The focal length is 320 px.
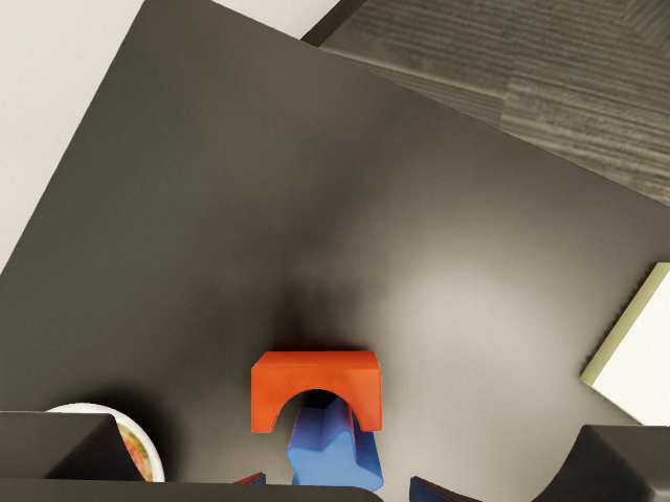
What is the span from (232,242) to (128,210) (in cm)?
6.2

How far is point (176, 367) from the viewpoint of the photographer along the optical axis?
0.18 metres

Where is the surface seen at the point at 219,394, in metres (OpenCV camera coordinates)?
(-0.063, 0.079, 0.175)

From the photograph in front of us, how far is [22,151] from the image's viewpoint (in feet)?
1.84

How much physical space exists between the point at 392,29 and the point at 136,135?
1103 mm

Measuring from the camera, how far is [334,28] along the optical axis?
100.5 centimetres

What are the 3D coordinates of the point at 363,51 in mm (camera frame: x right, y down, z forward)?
(93, -641, 1024)

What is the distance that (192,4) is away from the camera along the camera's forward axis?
18.7cm

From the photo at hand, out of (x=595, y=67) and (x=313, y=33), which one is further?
(x=595, y=67)

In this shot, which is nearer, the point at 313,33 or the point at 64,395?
the point at 64,395

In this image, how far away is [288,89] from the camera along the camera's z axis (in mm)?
184

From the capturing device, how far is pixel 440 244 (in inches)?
7.04

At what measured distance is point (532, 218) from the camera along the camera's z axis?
0.588ft

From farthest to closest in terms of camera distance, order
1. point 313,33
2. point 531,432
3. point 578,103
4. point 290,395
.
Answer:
point 578,103 → point 313,33 → point 531,432 → point 290,395

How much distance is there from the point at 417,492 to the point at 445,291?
0.09 m

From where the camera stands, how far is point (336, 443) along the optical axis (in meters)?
0.13

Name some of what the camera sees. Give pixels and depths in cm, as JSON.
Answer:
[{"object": "orange arch block", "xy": [297, 370], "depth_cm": 14.6}]

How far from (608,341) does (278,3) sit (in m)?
0.91
